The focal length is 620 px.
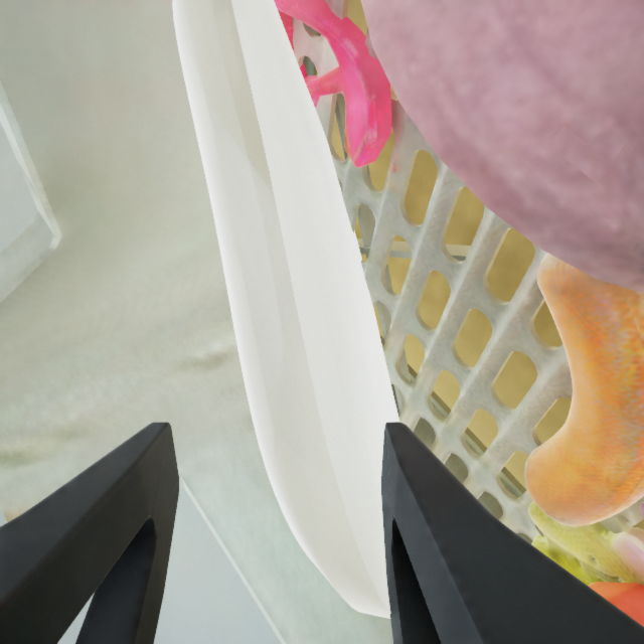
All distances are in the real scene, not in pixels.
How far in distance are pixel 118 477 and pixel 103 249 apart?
0.138 metres

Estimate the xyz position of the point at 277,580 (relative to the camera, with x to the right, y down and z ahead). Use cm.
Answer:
(-1.4, 8.1, 19.4)

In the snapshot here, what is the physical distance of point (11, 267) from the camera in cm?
19.0

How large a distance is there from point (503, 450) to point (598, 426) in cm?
6.1

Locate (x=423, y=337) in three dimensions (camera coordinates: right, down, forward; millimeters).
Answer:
(29, 4, 179)

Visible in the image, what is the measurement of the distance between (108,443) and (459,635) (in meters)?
0.187

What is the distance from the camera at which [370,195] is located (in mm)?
167

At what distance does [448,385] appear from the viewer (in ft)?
0.833

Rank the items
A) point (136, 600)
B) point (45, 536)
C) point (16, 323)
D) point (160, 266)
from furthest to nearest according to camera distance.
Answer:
point (160, 266), point (16, 323), point (136, 600), point (45, 536)

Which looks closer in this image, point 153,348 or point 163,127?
point 163,127

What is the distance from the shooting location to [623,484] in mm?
118

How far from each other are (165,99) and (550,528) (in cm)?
15.5

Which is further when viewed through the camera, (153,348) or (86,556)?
(153,348)

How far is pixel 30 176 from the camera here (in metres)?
0.165

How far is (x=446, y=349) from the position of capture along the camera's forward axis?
6.77 inches

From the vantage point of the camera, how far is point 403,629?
0.268 ft

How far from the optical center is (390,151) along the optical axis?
210 millimetres
